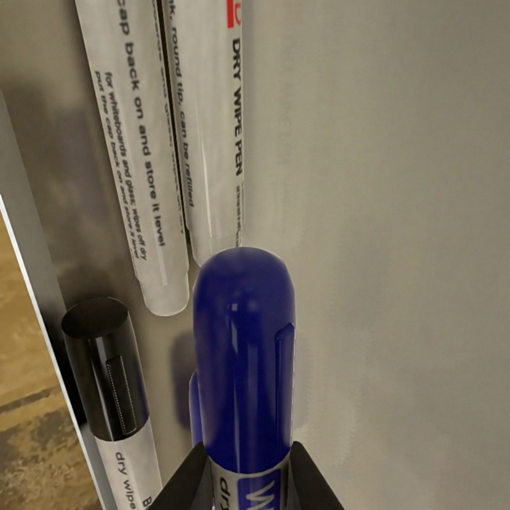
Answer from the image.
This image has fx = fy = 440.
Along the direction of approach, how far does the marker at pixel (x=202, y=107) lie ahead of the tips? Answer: roughly 0.027 metres
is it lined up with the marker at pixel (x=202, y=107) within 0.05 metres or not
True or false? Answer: false
